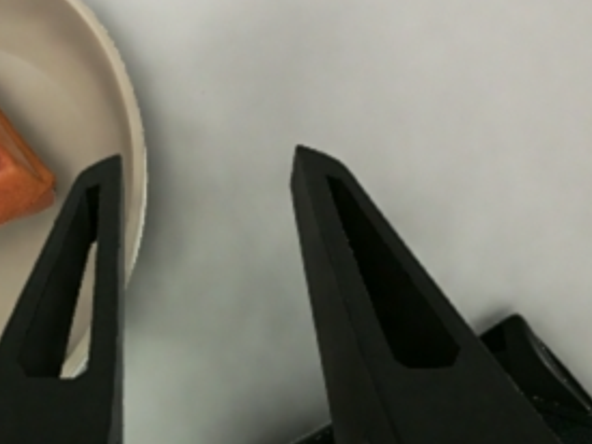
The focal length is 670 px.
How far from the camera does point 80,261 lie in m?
0.106

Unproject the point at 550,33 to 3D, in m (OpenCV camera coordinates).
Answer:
(0.086, -0.065, 0.261)

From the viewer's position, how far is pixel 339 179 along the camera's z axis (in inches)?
4.49

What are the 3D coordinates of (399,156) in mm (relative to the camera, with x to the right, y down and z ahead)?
(35, -23, 252)

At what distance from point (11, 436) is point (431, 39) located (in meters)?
0.231

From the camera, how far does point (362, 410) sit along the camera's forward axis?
0.265 ft

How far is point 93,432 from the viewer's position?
66mm

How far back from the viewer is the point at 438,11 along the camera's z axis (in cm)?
26.6

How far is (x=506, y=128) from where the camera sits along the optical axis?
252 millimetres

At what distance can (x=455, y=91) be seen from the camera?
0.844 feet

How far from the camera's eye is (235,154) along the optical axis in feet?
0.841

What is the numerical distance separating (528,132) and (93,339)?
8.12 inches

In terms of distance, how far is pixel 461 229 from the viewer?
0.244 meters

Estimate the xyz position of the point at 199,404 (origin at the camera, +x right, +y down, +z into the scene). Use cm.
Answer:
(-3.5, 6.4, 23.3)

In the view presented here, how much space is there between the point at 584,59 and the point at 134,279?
0.175 meters
